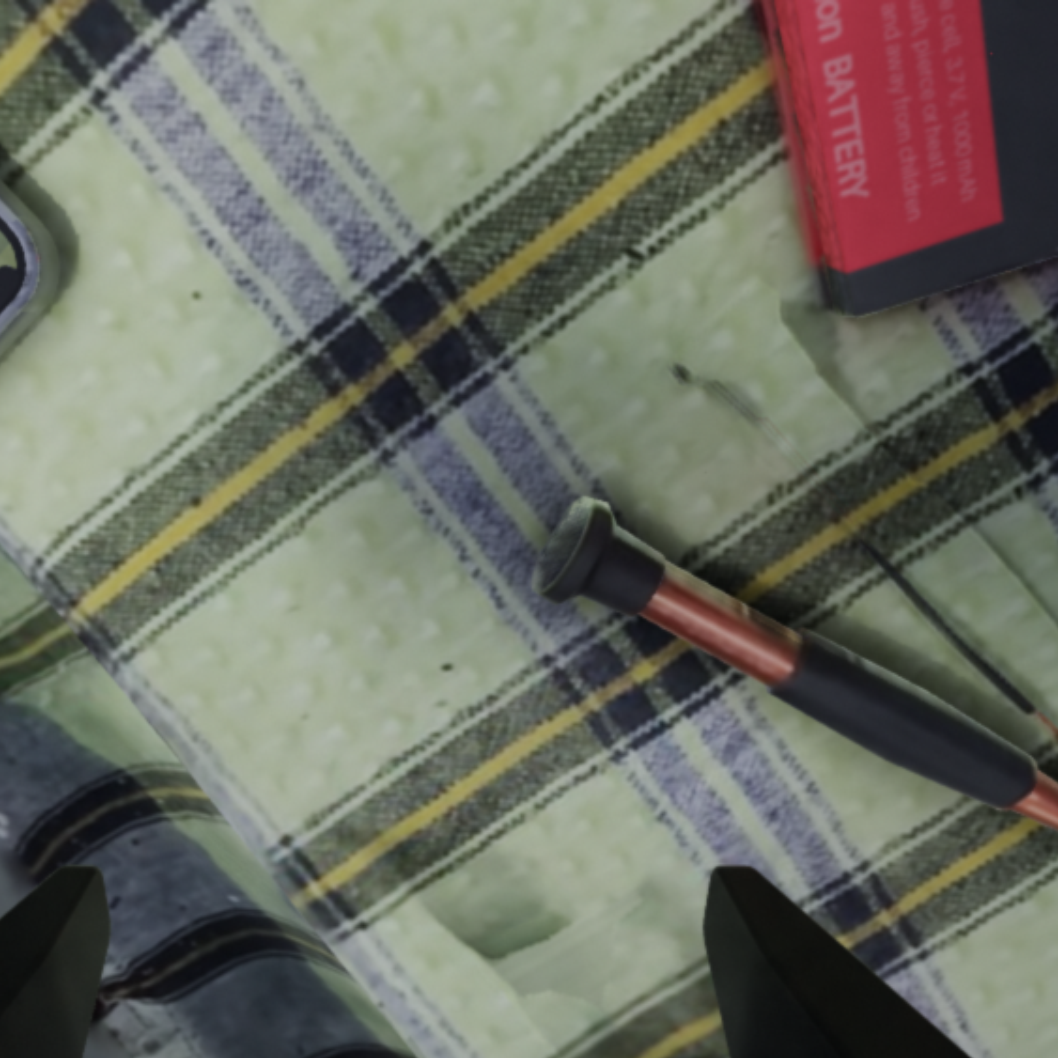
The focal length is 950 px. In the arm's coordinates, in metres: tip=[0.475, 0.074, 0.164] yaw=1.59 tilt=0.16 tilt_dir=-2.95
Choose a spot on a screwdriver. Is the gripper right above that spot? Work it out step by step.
Screwdriver: pixel (955, 739)
Going straight down, the gripper lands at: (419, 665)
Error right in the image ≈ 0.090 m
Error up in the image ≈ -0.007 m
Image right, in the arm's axes = (cos(yaw), sin(yaw)) = (cos(1.59), sin(1.59)) = (-0.019, 1.000)
Image up, in the arm's axes = (-sin(yaw), cos(yaw)) = (-1.000, -0.019)
Move = error right × image right + error up × image up = 0.090 × (-0.019, 1.000) + (-0.007) × (-1.000, -0.019) = (0.005, 0.090) m
Goal = tip + move = (0.475, 0.074) + (0.005, 0.090) = (0.480, 0.164) m
Distance to move = √(0.005² + 0.090²) = 0.090 m
Lined up (within 0.02 m)? 0.090 ≥ 0.02, so no
